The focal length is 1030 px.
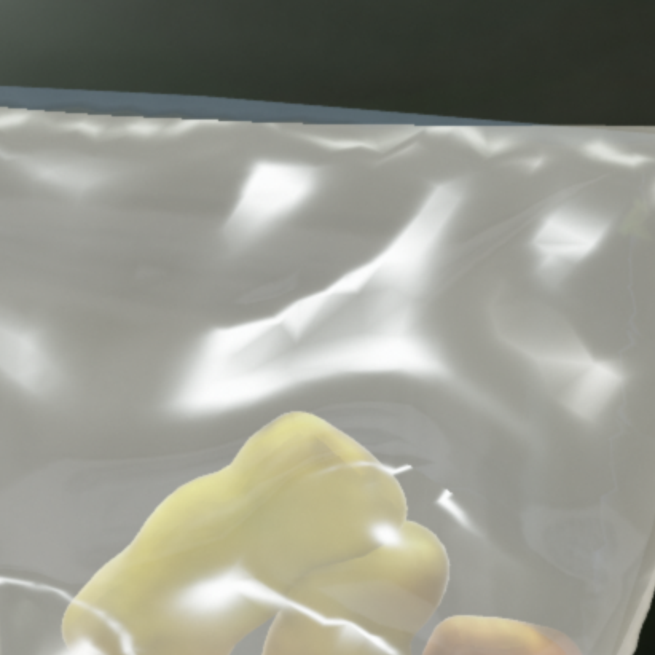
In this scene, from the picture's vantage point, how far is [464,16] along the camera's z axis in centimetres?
8.5

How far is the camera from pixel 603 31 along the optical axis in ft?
0.284

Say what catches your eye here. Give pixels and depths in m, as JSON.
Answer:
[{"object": "clear plastic packet", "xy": [319, 480], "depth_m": 0.076}]

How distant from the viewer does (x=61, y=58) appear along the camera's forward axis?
0.081m

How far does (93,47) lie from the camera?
81mm

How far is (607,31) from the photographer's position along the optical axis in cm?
8.6
